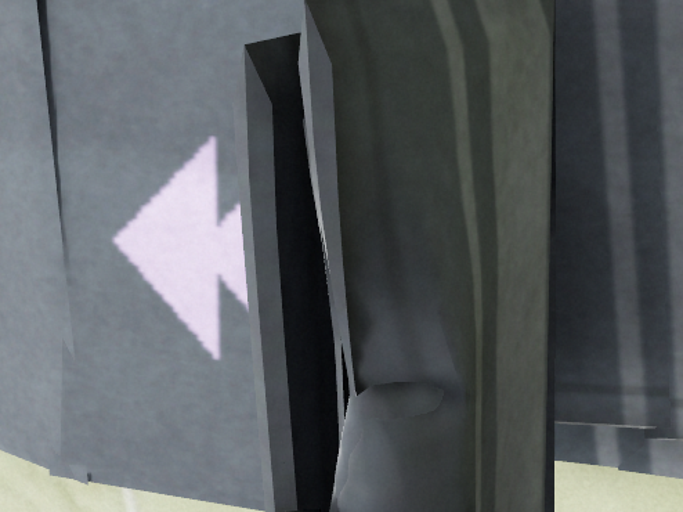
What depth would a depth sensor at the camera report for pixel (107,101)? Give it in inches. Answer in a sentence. The camera is 9.2 inches from pixel (107,101).
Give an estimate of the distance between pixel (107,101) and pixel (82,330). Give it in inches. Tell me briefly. Looks like 1.8 inches.
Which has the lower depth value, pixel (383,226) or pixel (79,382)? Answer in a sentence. Pixel (383,226) is in front.
